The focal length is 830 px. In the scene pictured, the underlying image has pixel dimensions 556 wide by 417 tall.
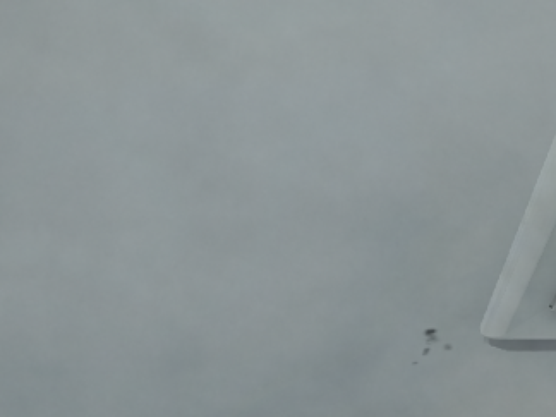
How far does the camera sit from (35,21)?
0.622ft

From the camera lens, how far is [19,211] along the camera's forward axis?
236mm

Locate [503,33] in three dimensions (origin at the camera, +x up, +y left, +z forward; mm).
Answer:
(40, -51, 188)

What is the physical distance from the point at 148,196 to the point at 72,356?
0.291 ft

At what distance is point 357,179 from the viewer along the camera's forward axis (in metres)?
0.225

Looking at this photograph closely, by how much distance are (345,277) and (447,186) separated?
0.050 m

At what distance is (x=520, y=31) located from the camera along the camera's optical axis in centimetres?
18.8

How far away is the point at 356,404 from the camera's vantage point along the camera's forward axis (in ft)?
1.068

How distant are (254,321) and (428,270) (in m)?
0.061

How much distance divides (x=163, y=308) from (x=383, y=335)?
75mm

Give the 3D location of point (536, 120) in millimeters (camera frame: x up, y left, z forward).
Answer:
(23, -66, 208)

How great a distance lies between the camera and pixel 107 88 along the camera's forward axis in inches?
7.99

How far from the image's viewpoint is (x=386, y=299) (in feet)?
0.883

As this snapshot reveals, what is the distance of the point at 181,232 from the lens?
0.242 meters

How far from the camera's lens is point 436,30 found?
188 millimetres

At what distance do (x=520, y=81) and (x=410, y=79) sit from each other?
27 mm

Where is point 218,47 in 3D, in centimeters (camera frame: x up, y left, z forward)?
(3.5, 1.2, 19.3)
